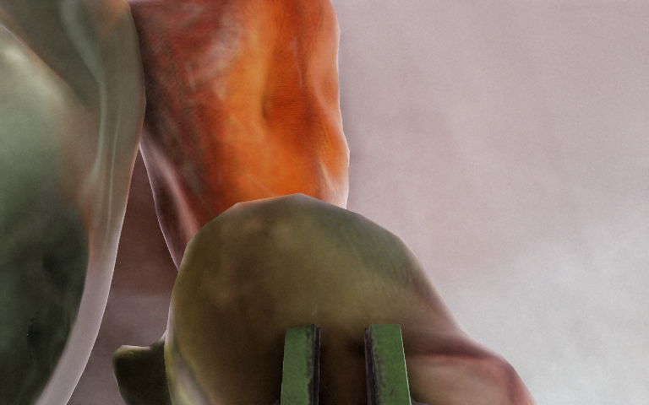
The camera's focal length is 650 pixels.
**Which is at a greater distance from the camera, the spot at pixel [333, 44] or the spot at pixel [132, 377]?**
The spot at pixel [333, 44].

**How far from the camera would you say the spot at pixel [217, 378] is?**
0.160 meters.

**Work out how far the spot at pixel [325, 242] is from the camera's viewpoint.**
0.172 meters.

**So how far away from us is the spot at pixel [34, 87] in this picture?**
0.188 meters.

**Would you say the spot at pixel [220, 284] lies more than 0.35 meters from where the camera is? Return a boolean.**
False

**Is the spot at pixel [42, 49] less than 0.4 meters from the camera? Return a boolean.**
True

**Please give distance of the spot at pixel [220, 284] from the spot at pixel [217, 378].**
0.023 meters.

